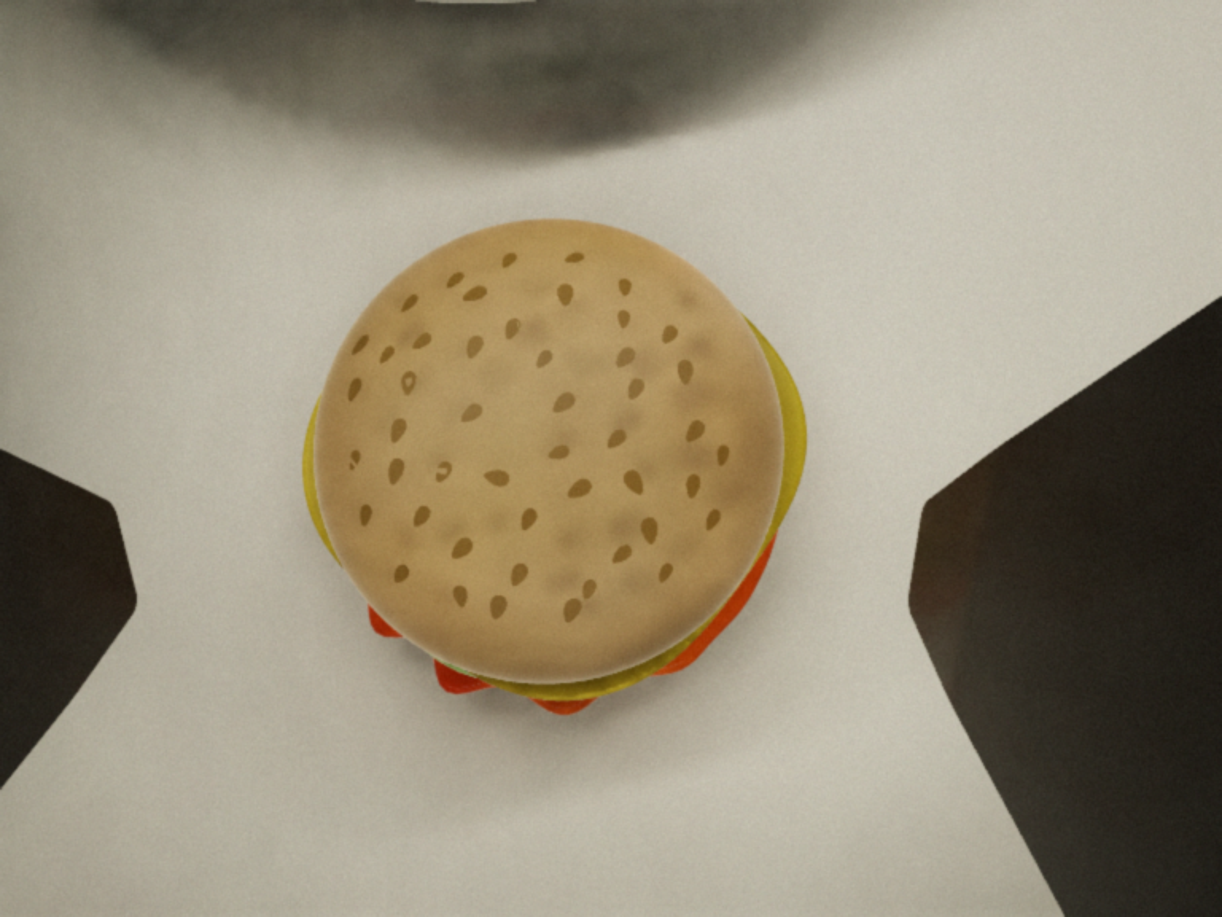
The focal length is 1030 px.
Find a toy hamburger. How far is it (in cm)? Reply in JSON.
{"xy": [635, 459], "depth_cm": 12.8}
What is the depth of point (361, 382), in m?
0.135
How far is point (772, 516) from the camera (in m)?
0.142
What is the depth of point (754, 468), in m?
0.135
